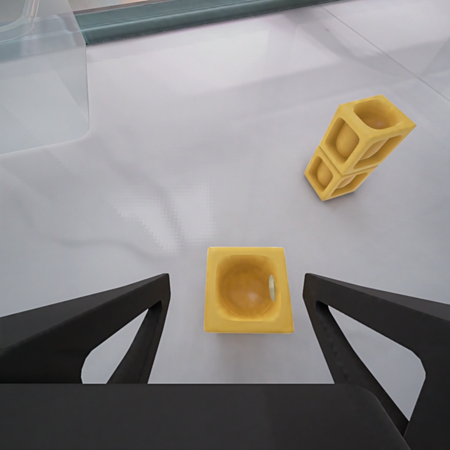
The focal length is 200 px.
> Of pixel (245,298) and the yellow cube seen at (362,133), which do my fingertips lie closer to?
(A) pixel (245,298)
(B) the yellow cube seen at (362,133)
A
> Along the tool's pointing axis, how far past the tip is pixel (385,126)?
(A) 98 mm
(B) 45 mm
A
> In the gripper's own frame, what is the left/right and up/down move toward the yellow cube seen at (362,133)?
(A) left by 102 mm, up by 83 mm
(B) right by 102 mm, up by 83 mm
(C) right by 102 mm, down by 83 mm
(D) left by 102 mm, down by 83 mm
B
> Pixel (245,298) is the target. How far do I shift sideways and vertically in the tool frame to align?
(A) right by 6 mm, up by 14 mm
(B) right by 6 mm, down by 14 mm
B
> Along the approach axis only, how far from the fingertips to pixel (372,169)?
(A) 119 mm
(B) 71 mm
A
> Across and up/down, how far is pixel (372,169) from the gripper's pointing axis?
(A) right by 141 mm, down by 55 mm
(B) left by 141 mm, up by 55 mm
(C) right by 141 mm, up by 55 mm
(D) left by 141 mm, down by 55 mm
C
